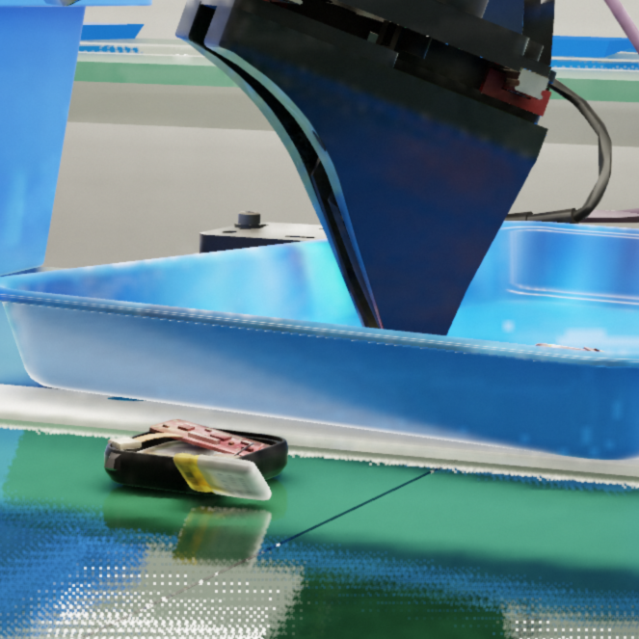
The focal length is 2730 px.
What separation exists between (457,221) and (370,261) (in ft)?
0.092

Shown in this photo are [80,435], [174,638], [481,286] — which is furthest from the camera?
[481,286]

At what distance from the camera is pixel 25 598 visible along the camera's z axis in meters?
0.562

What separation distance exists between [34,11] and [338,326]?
15.51 inches

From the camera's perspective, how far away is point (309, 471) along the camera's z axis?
70.9 cm

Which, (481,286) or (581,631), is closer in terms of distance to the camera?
(581,631)

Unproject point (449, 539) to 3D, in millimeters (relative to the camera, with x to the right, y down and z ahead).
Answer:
(30, 51, 629)

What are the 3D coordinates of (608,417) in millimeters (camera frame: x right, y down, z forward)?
(74, 25, 702)

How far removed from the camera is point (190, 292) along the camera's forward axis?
2.947 ft

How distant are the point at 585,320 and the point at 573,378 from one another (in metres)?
0.294

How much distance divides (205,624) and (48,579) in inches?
1.99

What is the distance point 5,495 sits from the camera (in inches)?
26.35

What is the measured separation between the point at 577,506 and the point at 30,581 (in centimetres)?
15.6

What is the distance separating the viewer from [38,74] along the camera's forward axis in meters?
1.104

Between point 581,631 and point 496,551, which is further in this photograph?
point 496,551

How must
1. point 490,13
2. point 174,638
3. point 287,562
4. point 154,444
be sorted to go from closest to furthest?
point 174,638 < point 287,562 < point 154,444 < point 490,13

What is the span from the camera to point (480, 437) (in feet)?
2.382

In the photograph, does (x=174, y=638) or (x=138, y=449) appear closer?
(x=174, y=638)

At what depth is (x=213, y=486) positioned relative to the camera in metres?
0.662

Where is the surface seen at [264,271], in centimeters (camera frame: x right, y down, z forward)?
(-1.9, -1.7, 93.4)

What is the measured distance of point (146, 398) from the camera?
0.792 metres

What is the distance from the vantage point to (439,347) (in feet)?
2.336

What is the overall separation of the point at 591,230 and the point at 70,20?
23.8 centimetres
